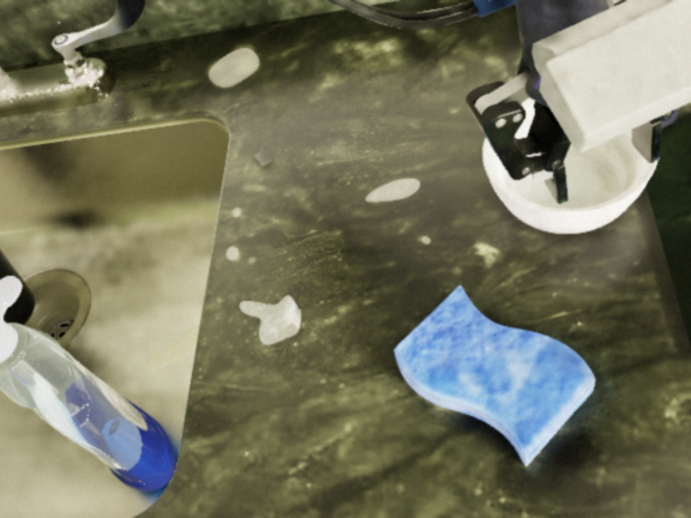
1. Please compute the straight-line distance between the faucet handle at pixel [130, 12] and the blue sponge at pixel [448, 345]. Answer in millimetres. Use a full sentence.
The segment joining the faucet handle at pixel [130, 12] and the blue sponge at pixel [448, 345] has a length of 458 millimeters.
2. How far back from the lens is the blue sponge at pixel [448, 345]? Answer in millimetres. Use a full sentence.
The blue sponge at pixel [448, 345] appears at a camera distance of 487 millimeters.
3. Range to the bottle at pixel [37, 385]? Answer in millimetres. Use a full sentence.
The bottle at pixel [37, 385] appears at a camera distance of 493 millimeters.
